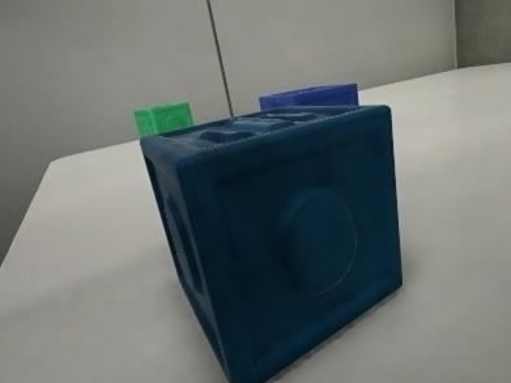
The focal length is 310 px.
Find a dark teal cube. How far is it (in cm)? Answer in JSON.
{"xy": [289, 238], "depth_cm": 6.6}
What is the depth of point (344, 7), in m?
0.77
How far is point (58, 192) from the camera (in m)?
0.27
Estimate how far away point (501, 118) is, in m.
0.28
